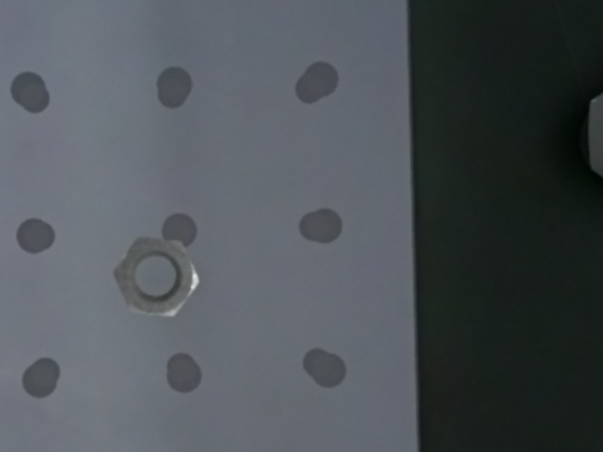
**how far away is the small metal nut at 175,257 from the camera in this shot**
22.7 centimeters

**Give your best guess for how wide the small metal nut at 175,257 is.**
1.4 centimeters

